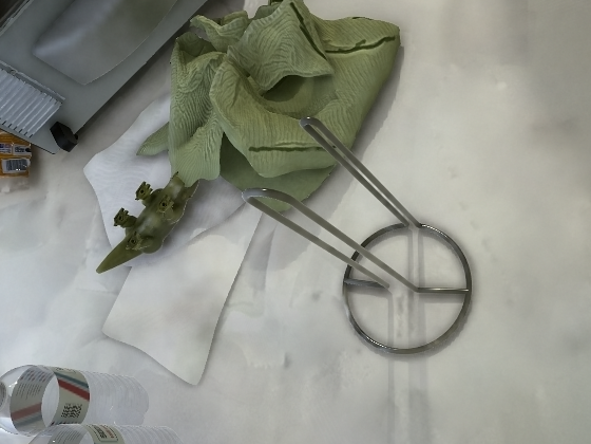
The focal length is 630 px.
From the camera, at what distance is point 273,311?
66.2cm

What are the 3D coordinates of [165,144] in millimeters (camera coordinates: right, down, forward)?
(-161, -96, 776)

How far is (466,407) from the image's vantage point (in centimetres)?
54.8

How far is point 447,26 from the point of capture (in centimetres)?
66.7

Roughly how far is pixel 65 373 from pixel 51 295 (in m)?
0.240

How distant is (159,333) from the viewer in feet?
2.356

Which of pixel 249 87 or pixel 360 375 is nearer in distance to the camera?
pixel 360 375

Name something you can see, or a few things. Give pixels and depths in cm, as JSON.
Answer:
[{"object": "green cloth", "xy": [234, 114], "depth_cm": 64.2}, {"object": "white sheet", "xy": [175, 310], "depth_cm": 71.8}, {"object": "green dinosaur", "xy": [139, 235], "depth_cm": 70.6}, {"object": "metal wire holder", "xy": [248, 198], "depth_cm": 38.1}]

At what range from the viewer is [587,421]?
19.86 inches

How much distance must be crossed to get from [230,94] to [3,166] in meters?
0.417

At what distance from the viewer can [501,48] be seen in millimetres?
631

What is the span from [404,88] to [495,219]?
0.177 meters

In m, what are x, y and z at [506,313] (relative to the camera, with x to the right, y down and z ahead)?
(0.184, 0.080, 0.556)

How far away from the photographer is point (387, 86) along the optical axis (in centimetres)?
67.9

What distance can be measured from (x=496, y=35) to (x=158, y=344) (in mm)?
490

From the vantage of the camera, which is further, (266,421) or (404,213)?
(266,421)

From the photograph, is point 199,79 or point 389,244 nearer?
point 389,244

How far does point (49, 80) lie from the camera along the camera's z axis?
0.775 m
